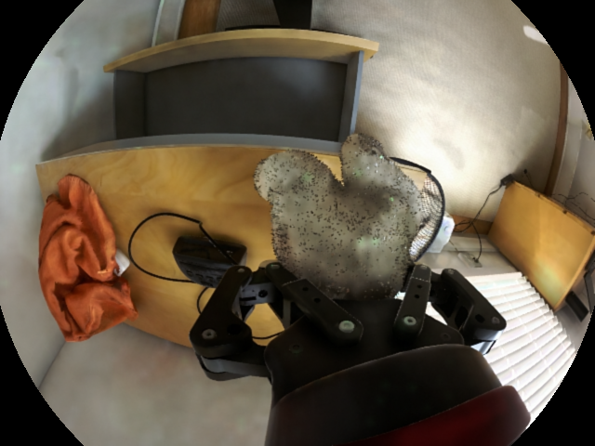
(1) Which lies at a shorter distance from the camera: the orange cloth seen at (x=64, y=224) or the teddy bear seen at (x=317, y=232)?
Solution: the teddy bear
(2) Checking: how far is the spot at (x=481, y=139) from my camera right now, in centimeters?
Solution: approx. 81.1 centimeters
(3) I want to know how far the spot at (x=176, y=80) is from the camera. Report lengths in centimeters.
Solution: approx. 52.8 centimeters
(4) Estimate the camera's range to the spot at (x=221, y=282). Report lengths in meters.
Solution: approx. 0.099 meters
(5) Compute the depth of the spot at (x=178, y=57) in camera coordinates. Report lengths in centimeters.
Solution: approx. 42.0 centimeters
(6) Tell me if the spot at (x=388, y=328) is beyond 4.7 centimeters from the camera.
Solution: yes
